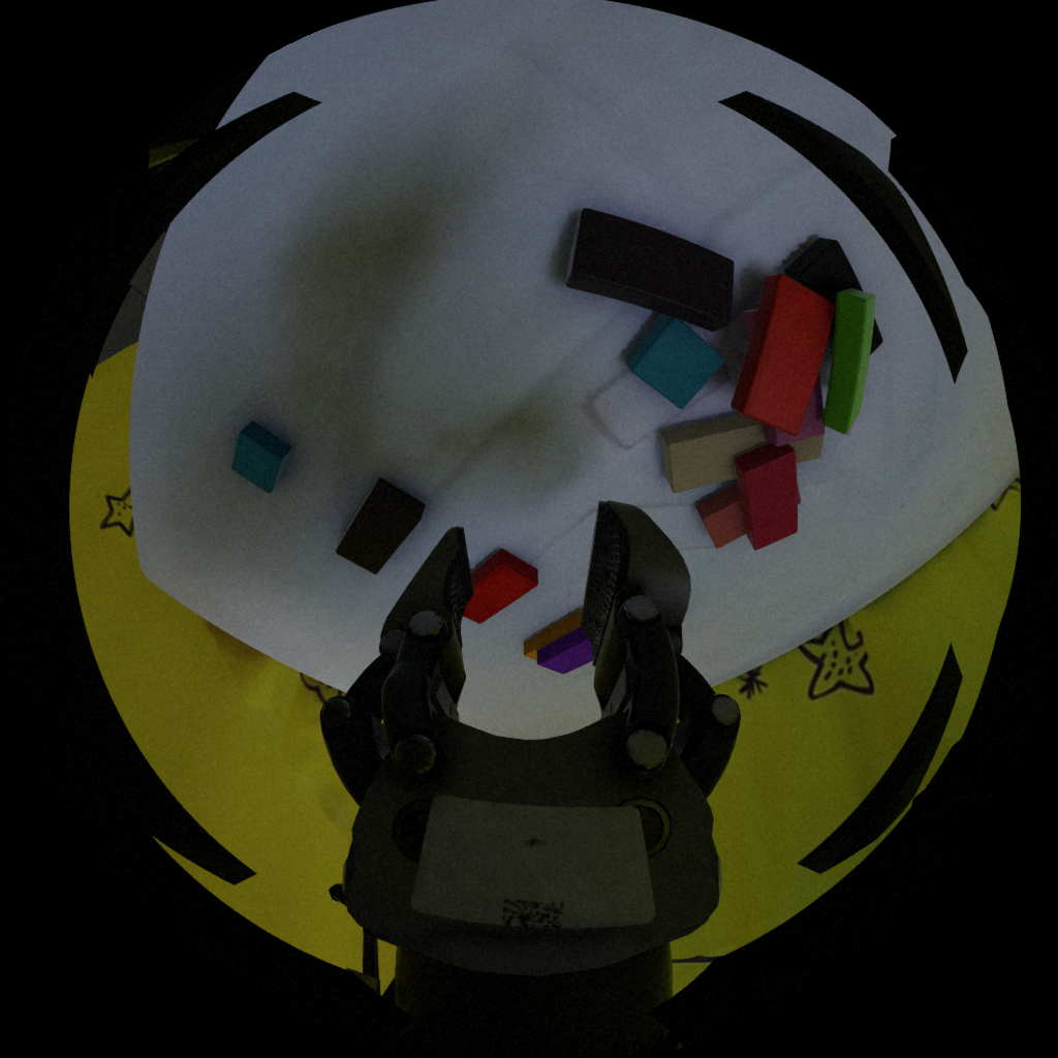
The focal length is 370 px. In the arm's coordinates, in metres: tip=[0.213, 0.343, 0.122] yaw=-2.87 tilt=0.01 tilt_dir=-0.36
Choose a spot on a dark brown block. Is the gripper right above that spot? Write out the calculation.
Dark brown block: at (690, 283)
Spot straight below the gripper: (529, 455)
Gap right in the image ~ 0.056 m
Gap up in the image ~ 0.086 m
Image right, in the arm's axes = (cos(yaw), sin(yaw)) = (cos(-2.87), sin(-2.87)) = (-0.963, -0.268)
Image up, in the arm's axes = (-sin(yaw), cos(yaw)) = (0.268, -0.963)
Move = gap right * image right + gap up * image up = 0.056 * (-0.963, -0.268) + 0.086 * (0.268, -0.963) = (-0.031, -0.098) m
Target = tip + move = (0.213, 0.343) + (-0.031, -0.098) = (0.182, 0.245) m
Length of the move = sqrt((-0.031)**2 + (-0.098)**2) = 0.103 m
Lined up (within 0.02 m)? 0.103 >= 0.02, so no
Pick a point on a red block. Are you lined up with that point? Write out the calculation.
Red block: at (783, 332)
Spot straight below the gripper: (529, 455)
Gap right in the image ~ 0.095 m
Gap up in the image ~ 0.076 m
Image right, in the arm's axes = (cos(yaw), sin(yaw)) = (cos(-2.87), sin(-2.87)) = (-0.963, -0.268)
Image up, in the arm's axes = (-sin(yaw), cos(yaw)) = (0.268, -0.963)
Move = gap right * image right + gap up * image up = 0.095 * (-0.963, -0.268) + 0.076 * (0.268, -0.963) = (-0.071, -0.099) m
Target = tip + move = (0.213, 0.343) + (-0.071, -0.099) = (0.142, 0.244) m
Length of the move = sqrt((-0.071)**2 + (-0.099)**2) = 0.122 m
Lined up (within 0.02 m)? 0.122 >= 0.02, so no
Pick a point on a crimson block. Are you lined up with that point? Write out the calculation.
Crimson block: at (766, 511)
Spot straight below the gripper: (529, 455)
Gap right in the image ~ 0.119 m
Gap up in the image ~ -0.012 m
Image right, in the arm's axes = (cos(yaw), sin(yaw)) = (cos(-2.87), sin(-2.87)) = (-0.963, -0.268)
Image up, in the arm's axes = (-sin(yaw), cos(yaw)) = (0.268, -0.963)
Move = gap right * image right + gap up * image up = 0.119 * (-0.963, -0.268) + (-0.012) * (0.268, -0.963) = (-0.118, -0.020) m
Target = tip + move = (0.213, 0.343) + (-0.118, -0.020) = (0.095, 0.323) m
Length of the move = sqrt((-0.118)**2 + (-0.020)**2) = 0.120 m
Lined up (within 0.02 m)? 0.120 >= 0.02, so no
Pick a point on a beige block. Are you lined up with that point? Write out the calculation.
Beige block: at (685, 452)
Spot straight below the gripper: (529, 455)
Gap right in the image ~ 0.071 m
Gap up in the image ~ 0.011 m
Image right, in the arm's axes = (cos(yaw), sin(yaw)) = (cos(-2.87), sin(-2.87)) = (-0.963, -0.268)
Image up, in the arm's axes = (-sin(yaw), cos(yaw)) = (0.268, -0.963)
Move = gap right * image right + gap up * image up = 0.071 * (-0.963, -0.268) + 0.011 * (0.268, -0.963) = (-0.065, -0.030) m
Target = tip + move = (0.213, 0.343) + (-0.065, -0.030) = (0.148, 0.313) m
Length of the move = sqrt((-0.065)**2 + (-0.030)**2) = 0.072 m
Lined up (within 0.02 m)? 0.072 >= 0.02, so no
